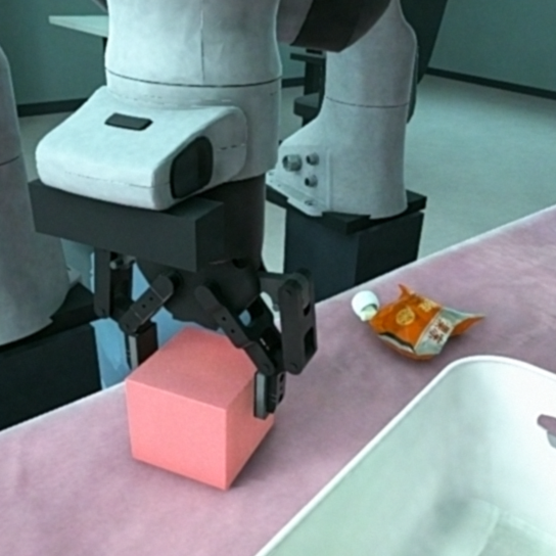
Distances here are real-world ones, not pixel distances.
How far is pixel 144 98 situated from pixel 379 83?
51.0 centimetres

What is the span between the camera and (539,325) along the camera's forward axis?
1.961ft

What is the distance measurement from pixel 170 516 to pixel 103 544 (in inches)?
1.58

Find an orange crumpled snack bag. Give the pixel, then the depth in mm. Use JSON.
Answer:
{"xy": [411, 330], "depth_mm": 537}

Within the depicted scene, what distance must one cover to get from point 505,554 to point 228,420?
0.602 feet

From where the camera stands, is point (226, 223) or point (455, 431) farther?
point (455, 431)

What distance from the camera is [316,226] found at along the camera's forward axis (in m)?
0.85

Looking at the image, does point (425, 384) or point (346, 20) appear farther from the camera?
point (425, 384)

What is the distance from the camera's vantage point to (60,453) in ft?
1.39

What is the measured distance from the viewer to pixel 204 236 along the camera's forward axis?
0.28 meters

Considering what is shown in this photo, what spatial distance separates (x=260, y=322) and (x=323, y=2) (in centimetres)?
19.1

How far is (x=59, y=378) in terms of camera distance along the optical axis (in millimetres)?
568

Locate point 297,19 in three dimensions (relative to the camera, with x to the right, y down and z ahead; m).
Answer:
(0.012, -0.153, 0.371)

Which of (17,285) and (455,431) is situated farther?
(17,285)

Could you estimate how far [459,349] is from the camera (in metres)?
0.56

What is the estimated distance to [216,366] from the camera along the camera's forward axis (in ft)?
1.33

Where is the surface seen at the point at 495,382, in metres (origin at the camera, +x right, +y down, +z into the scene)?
(0.127, 0.061, 0.350)

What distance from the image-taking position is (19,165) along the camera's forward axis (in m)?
0.51
